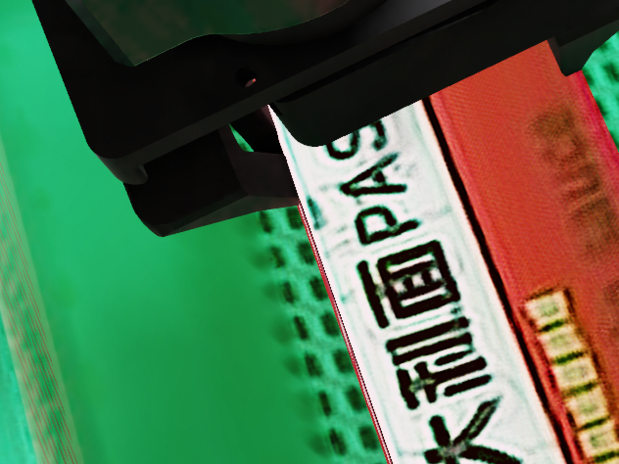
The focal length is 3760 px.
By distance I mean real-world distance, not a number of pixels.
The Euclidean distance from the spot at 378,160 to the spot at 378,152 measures 0.2 centimetres.
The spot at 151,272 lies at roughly 84.0 centimetres from the camera.
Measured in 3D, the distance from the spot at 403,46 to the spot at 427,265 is 7.0 centimetres.
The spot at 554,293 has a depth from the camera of 71.6 centimetres.
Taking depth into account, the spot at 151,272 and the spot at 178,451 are 5.5 centimetres apart.
